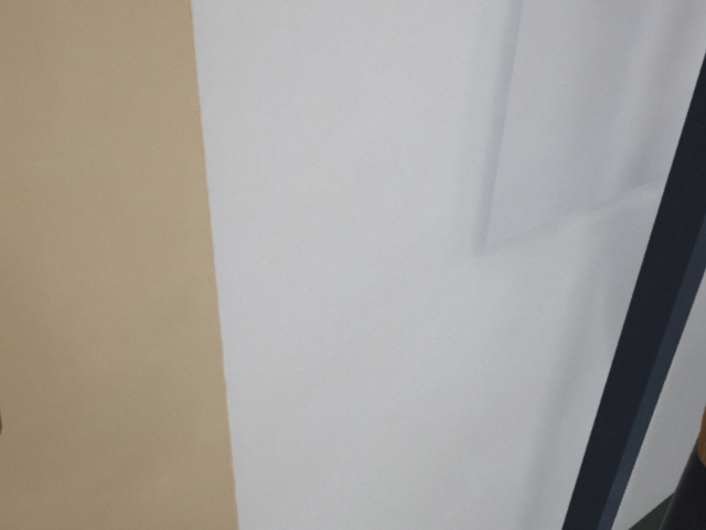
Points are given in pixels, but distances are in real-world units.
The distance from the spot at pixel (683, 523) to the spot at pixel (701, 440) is 90 cm.
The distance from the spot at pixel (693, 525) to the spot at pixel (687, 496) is 4 cm.
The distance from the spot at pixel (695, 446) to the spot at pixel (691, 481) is 5 cm.
